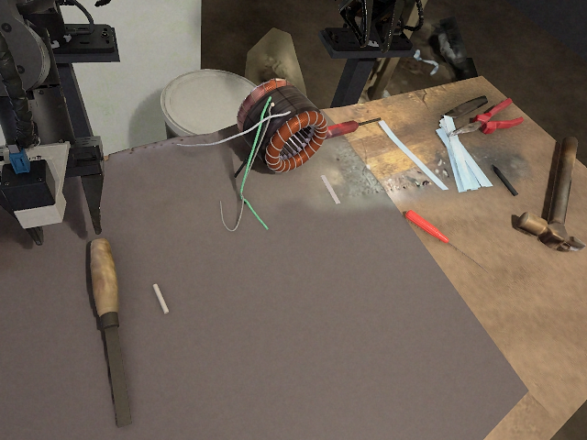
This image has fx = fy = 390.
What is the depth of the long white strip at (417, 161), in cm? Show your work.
Real size ≈ 16.7 cm
Opposite edges: (379, 121), (444, 189)
Size in the image = √((444 - 379)² + (189 - 121)²) = 94 px
Depth = focal length · real size / size in the image = 390 · 16.7 / 94 = 69.3 cm
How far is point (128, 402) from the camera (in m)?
0.38
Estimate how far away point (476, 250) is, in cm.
58.5
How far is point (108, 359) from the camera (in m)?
0.39
